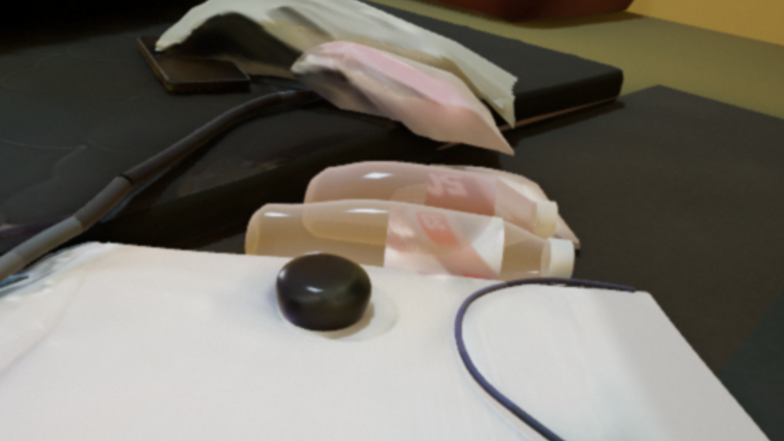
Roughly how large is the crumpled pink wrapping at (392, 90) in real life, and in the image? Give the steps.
True size: about 18.6 cm
Edge pixels: (296, 58), (495, 124)
Size in the image = sqrt((495 - 296)^2 + (124 - 58)^2) = 210 px
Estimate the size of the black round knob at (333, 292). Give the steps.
True size: about 5.0 cm
Edge pixels: (275, 292), (371, 292)
Size in the image = 371 - 275 = 96 px
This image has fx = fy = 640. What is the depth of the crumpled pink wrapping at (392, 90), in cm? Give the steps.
Depth = focal length * true size / size in the image = 640 * 18.6 / 210 = 56.7 cm
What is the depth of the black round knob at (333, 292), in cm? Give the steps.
Depth = focal length * true size / size in the image = 640 * 5.0 / 96 = 33.3 cm
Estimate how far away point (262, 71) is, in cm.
65.1
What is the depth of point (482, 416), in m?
0.289
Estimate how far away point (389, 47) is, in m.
0.624
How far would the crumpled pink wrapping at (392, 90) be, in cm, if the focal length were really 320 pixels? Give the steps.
Depth = focal length * true size / size in the image = 320 * 18.6 / 210 = 28.3 cm
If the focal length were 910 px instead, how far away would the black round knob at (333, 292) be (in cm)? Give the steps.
Depth = focal length * true size / size in the image = 910 * 5.0 / 96 = 47.4 cm
